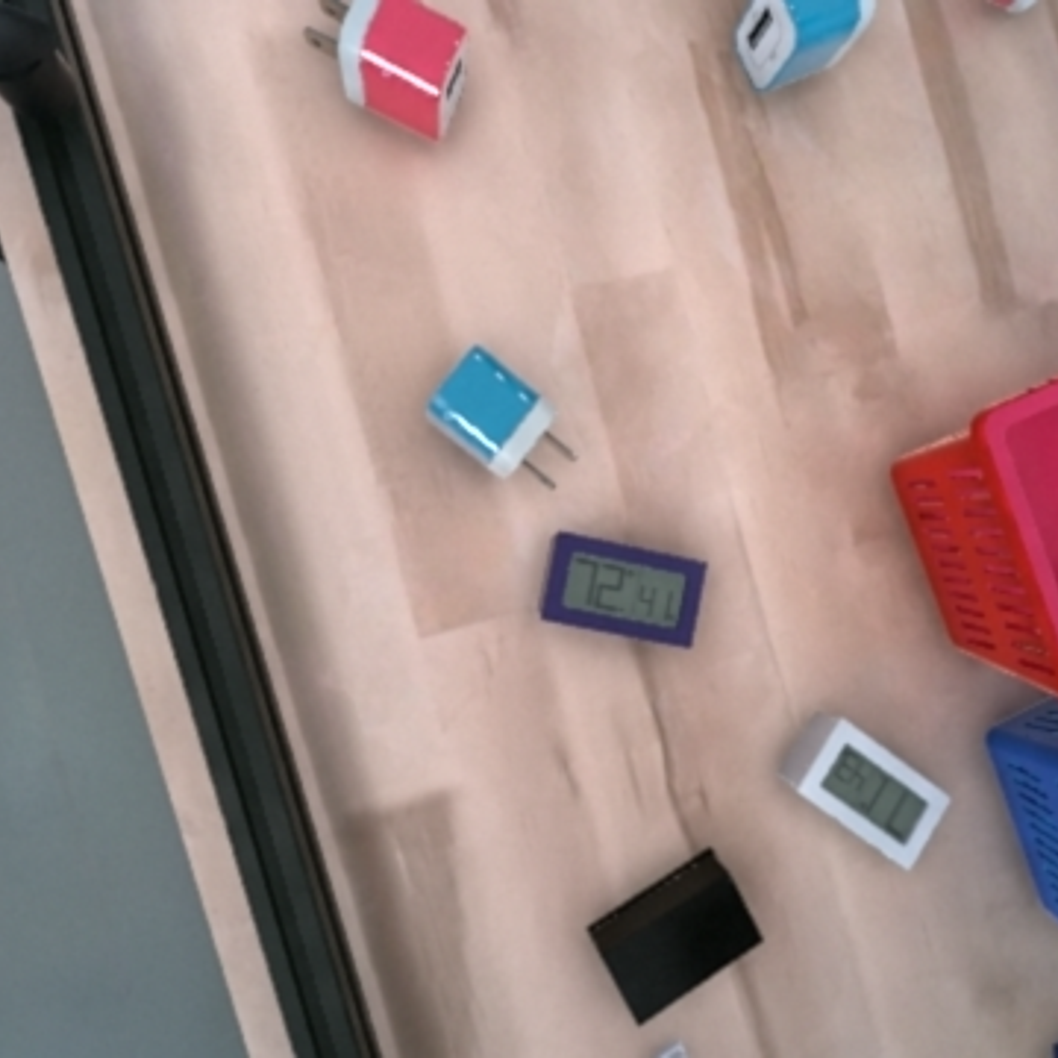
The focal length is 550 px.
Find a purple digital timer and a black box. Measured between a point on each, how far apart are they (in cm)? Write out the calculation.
Purple digital timer: pixel (609, 603), depth ≈ 19.6 cm
Black box: pixel (648, 953), depth ≈ 19.4 cm
Difference across the image ≈ 12.5 cm
Depth difference = 19.6 − 19.4 = 0.2 cm
Total distance = √(difference across the image² + depth difference²) = √(12.5² + 0.2²) = 12.5 cm
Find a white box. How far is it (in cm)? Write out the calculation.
Pixel: (850, 765)
Opposite edges: (799, 740), (931, 834)
Apparent size = √((931 − 799)² + (834 − 740)²) = 162 px
Physical size ≈ 5.9 cm
Distance = focal length × physical size ÷ apparent size = 550 × 5.9 ÷ 162 = 20.0 cm
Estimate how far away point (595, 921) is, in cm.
20.6
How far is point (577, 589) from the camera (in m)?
0.19
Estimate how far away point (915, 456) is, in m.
0.21
